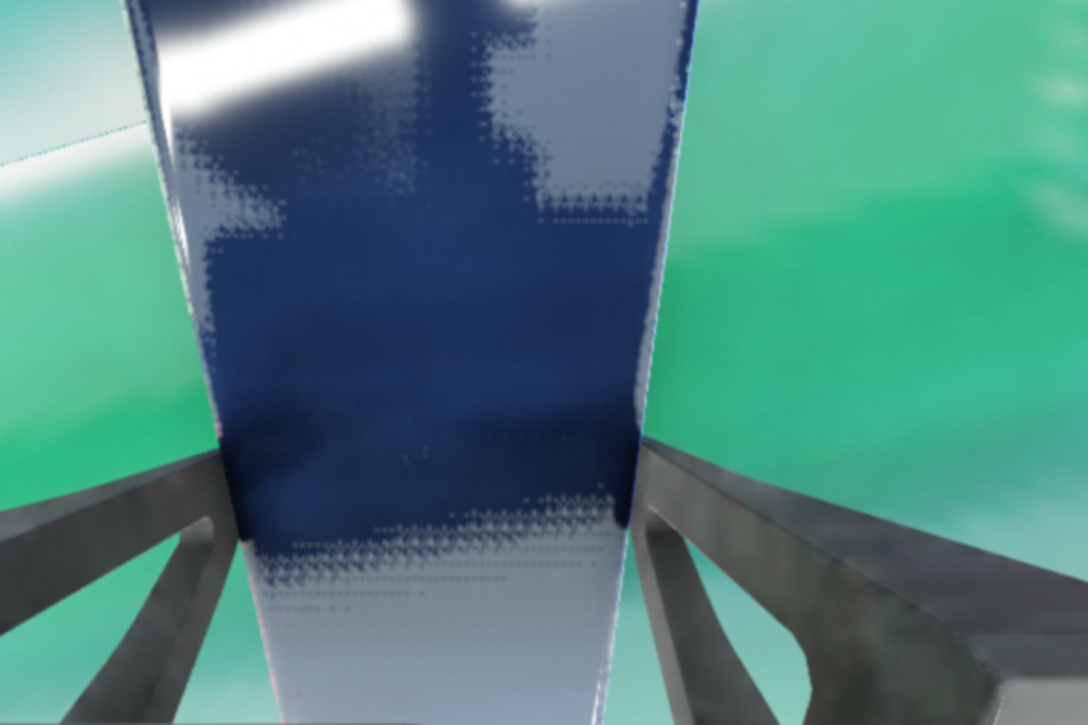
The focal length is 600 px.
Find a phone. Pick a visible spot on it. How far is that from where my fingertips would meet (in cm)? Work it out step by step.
Where the fingertips would meet: pixel (433, 471), depth ≈ 11.6 cm
Phone: pixel (403, 237), depth ≈ 8.8 cm
Forward = object depth - fingertip depth = 8.8 - 11.6 = -2.8 cm
Right of the fingertips ≈ -0.2 cm
Down from the fingertips ≈ -3.9 cm
Total distance = √(forward² + right² + down²) = √((-2.8)² + (-0.2)² + (-3.9)²) = 4.8 cm
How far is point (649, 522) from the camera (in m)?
0.102
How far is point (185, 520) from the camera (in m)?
0.095
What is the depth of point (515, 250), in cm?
8.8
